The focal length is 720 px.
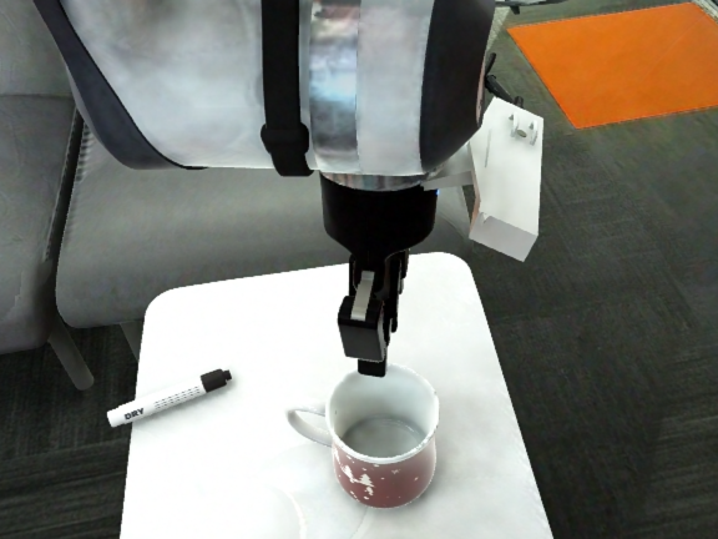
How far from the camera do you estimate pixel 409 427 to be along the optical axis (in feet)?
2.162

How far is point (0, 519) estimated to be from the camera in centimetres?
130.0

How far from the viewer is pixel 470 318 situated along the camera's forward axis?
2.468 feet

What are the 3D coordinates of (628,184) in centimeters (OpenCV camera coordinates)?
(68.8, -21.8, 183.6)

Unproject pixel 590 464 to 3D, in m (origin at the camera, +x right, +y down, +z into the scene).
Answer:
(0.424, 0.357, 1.321)

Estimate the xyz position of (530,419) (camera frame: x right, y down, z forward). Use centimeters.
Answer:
(33.0, 28.9, 138.9)

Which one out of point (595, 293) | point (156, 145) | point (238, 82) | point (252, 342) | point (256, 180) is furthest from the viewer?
point (595, 293)

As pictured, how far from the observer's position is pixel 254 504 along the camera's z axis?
62.4 centimetres

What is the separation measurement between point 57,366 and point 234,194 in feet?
2.089

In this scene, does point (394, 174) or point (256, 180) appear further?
point (256, 180)

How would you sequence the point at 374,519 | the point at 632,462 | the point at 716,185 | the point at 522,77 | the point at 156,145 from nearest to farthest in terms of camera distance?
the point at 156,145, the point at 374,519, the point at 632,462, the point at 716,185, the point at 522,77

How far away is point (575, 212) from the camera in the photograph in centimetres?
177.3

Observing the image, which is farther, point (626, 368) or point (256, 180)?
point (626, 368)

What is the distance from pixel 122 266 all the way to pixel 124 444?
437 mm

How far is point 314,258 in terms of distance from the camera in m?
1.116

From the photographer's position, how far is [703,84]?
211.8cm

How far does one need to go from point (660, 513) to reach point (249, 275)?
2.686 feet

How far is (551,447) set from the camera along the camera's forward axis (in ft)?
4.422

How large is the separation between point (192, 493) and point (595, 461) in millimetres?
916

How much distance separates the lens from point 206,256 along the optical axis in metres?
1.128

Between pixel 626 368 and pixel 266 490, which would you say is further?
pixel 626 368

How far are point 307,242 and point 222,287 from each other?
33.8cm

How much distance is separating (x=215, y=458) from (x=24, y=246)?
26.06 inches
